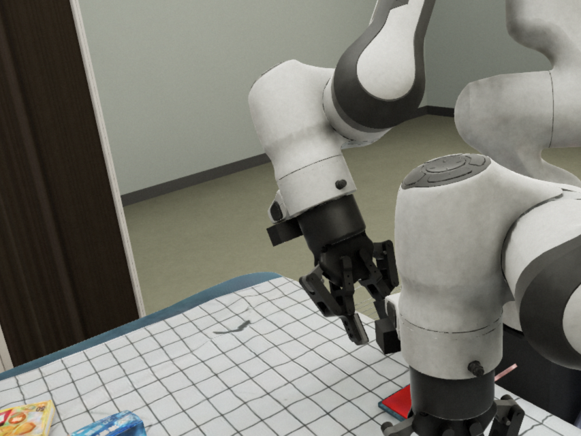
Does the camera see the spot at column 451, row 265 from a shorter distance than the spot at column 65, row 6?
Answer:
Yes
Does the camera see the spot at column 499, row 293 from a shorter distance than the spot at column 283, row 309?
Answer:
Yes
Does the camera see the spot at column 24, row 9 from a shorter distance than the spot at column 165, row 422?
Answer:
No
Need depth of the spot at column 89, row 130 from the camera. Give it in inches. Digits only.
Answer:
59.8
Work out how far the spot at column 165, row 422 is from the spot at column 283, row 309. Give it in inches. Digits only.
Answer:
13.1
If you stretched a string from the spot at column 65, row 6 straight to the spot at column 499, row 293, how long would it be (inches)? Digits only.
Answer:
50.1
